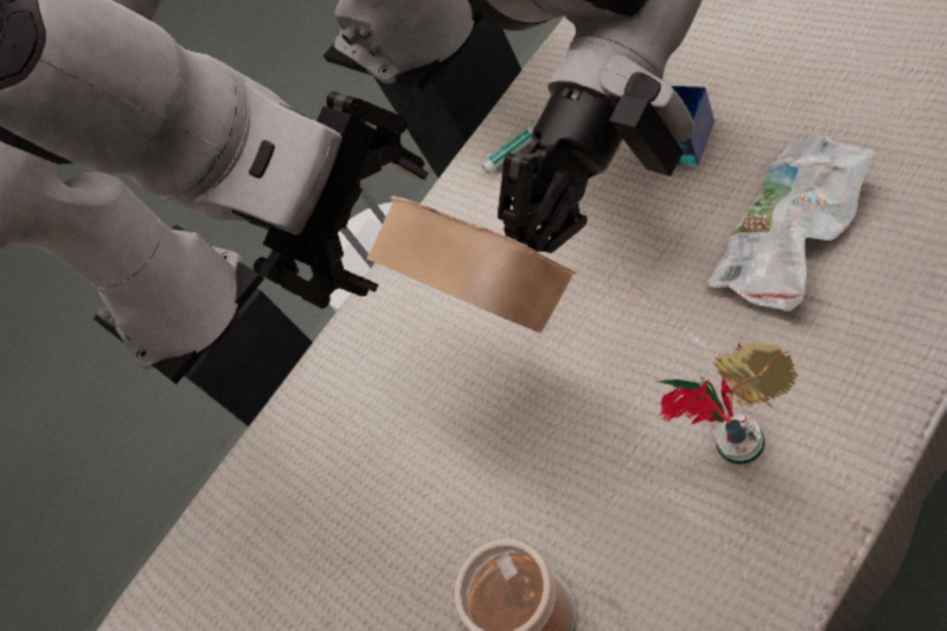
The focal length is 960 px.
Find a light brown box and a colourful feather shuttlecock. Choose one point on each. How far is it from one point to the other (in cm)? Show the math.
Light brown box: at (466, 255), depth ≈ 74.3 cm
Colourful feather shuttlecock: at (759, 381), depth ≈ 71.9 cm
Gap across the image ≈ 23.9 cm
Depth gap = 74.3 - 71.9 = 2.4 cm
Total distance = √(gap across the image² + depth gap²) = √(23.9² + 2.4²) = 24.0 cm
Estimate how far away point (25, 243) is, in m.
0.99
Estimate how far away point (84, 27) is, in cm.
46.7
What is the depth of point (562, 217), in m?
0.85
